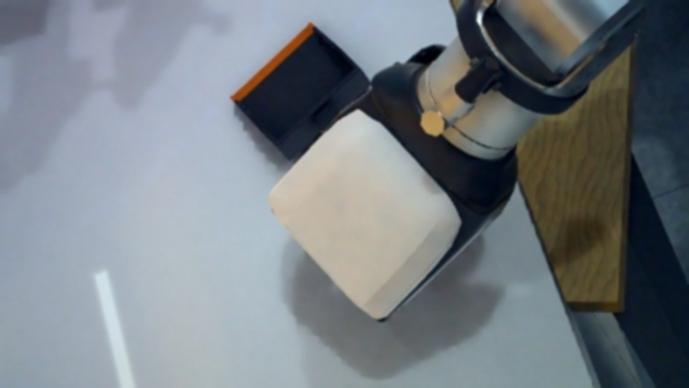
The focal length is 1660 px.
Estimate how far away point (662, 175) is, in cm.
174.6
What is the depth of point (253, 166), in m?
0.92
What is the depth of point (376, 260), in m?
0.76
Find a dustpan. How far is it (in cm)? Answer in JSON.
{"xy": [322, 68], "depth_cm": 91.5}
